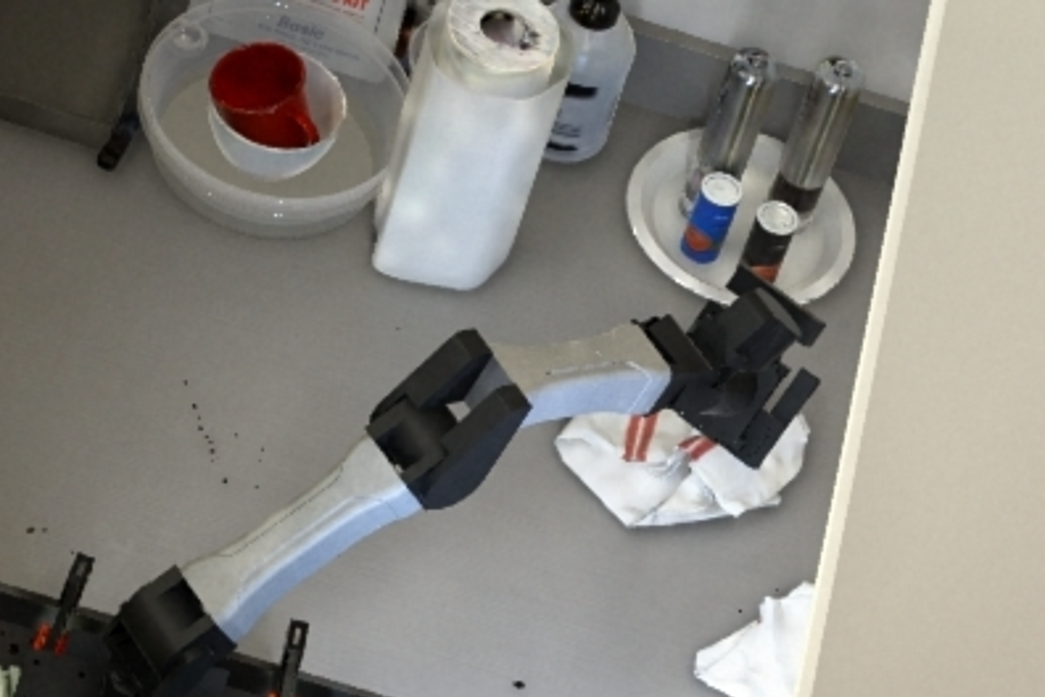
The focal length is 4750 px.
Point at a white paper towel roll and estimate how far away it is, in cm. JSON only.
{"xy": [484, 133], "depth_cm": 431.6}
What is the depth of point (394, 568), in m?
4.292
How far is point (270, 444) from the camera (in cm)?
433.7
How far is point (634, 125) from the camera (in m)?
4.683
